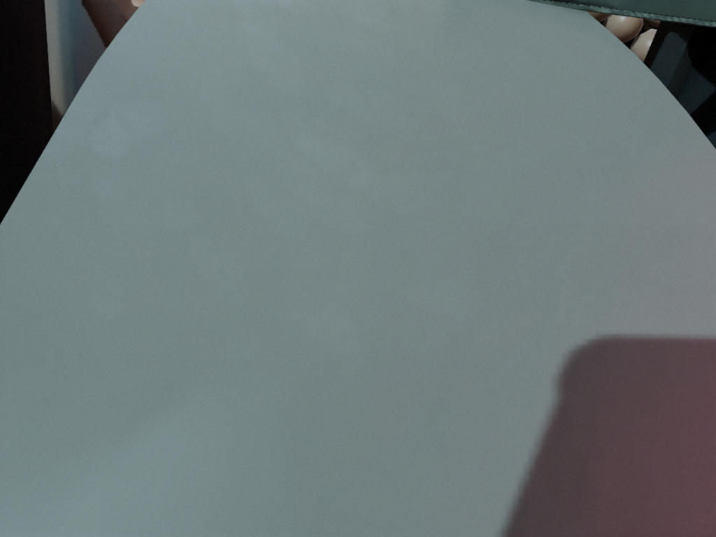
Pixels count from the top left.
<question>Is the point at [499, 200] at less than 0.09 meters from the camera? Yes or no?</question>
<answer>Yes.</answer>
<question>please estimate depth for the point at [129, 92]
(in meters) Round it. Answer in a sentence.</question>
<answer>The distance between the lens and the point at [129, 92] is 0.08 meters.</answer>
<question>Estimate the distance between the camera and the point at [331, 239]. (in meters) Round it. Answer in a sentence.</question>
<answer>The depth of the point at [331, 239] is 0.06 meters.</answer>
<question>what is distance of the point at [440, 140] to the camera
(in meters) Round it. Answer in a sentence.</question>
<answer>Relative to the camera, the point at [440, 140] sits at a depth of 0.08 meters.</answer>
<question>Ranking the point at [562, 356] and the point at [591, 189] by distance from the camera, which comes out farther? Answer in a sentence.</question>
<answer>Of the two, the point at [562, 356] and the point at [591, 189], the farther is the point at [591, 189].</answer>
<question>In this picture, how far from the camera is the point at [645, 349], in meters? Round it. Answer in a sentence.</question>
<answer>The z-distance from the camera to the point at [645, 349] is 0.05 meters.</answer>
